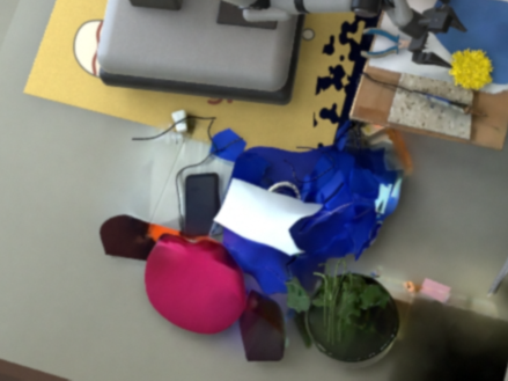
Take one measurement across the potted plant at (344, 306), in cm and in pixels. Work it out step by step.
Real size ≈ 23.6 cm
Endpoints: (322, 274), (380, 358)
Size in pixels = √((380 - 322)² + (358 - 274)²) = 102 px
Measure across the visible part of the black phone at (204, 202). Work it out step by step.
Real size ≈ 16.1 cm
Endpoints: (204, 172), (204, 236)
Size in pixels = 236 - 172 = 64 px
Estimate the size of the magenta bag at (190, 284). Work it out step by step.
Real size ≈ 25.1 cm
Endpoints: (144, 277), (246, 293)
Size in pixels = √((246 - 144)² + (293 - 277)²) = 103 px
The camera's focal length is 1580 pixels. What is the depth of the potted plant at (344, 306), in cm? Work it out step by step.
Distance = focal length · real size / size in pixels = 1580 · 23.6 / 102 = 365.6 cm
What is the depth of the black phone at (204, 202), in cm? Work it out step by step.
Distance = focal length · real size / size in pixels = 1580 · 16.1 / 64 = 397.5 cm
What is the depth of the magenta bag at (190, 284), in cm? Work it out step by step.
Distance = focal length · real size / size in pixels = 1580 · 25.1 / 103 = 385.0 cm
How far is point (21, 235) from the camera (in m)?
3.90
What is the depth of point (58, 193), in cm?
392.3
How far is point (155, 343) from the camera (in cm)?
376.9
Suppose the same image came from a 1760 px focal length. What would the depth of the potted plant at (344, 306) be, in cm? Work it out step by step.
Distance = focal length · real size / size in pixels = 1760 · 23.6 / 102 = 407.2 cm
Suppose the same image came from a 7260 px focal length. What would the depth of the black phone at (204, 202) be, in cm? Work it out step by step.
Distance = focal length · real size / size in pixels = 7260 · 16.1 / 64 = 1826.3 cm
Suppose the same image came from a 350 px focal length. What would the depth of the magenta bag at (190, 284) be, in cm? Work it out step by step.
Distance = focal length · real size / size in pixels = 350 · 25.1 / 103 = 85.3 cm
